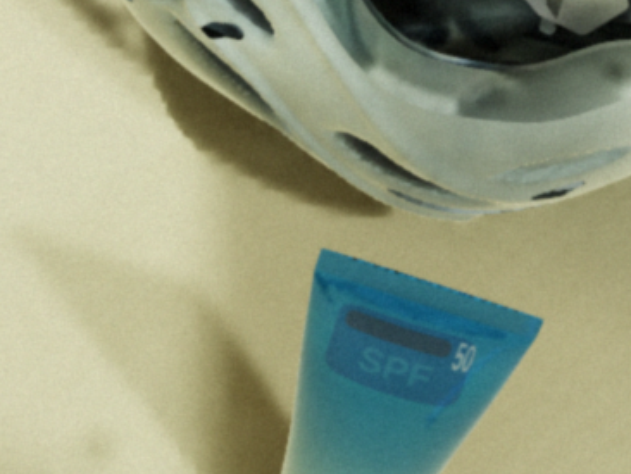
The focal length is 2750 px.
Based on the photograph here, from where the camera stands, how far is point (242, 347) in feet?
2.62

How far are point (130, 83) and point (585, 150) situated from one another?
169 millimetres

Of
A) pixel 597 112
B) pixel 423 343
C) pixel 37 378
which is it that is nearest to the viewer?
pixel 423 343

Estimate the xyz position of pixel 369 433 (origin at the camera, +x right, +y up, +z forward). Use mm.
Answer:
(14, -49, 686)

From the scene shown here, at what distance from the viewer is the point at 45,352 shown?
787mm

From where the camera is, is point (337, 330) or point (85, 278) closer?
point (337, 330)

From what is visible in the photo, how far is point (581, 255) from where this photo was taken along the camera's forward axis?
834mm

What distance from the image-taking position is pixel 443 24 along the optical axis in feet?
2.74

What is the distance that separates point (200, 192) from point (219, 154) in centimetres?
1.5

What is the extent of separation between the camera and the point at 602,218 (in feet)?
2.77

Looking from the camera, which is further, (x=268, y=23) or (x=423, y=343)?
(x=268, y=23)

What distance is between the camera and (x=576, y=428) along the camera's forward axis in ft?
2.63

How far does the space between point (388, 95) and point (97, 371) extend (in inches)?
5.06

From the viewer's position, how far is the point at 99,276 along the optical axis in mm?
804

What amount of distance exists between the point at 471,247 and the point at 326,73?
0.12 m

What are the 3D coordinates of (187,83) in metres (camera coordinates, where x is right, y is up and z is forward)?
(-0.039, 0.047, 0.845)

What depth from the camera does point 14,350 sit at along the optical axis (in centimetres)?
78.6
